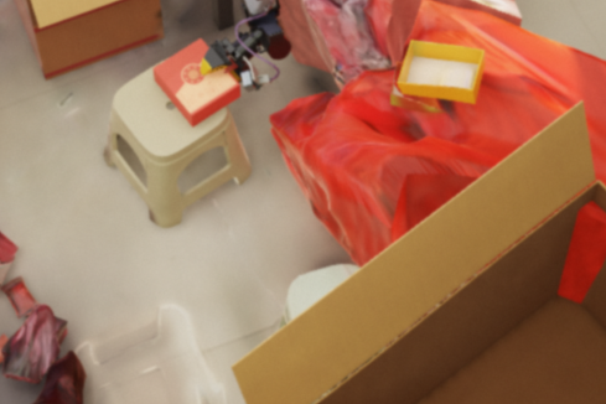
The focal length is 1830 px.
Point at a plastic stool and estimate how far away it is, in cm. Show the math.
Location: (158, 127)
Edges: (131, 79), (204, 195)
Size in the image = sqrt((204 - 131)**2 + (195 - 79)**2) = 137 px
Physical size ~ 34.5 cm
Distance from the camera = focal length * physical size / size in the image = 1830 * 34.5 / 137 = 460.8 cm
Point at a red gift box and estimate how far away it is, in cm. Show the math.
Location: (191, 102)
Edges: (181, 49), (219, 110)
Size in the image = sqrt((219 - 181)**2 + (110 - 49)**2) = 72 px
Physical size ~ 17.3 cm
Distance from the camera = focal length * physical size / size in the image = 1830 * 17.3 / 72 = 439.7 cm
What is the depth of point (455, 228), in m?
3.66
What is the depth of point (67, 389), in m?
4.20
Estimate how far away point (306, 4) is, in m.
4.33
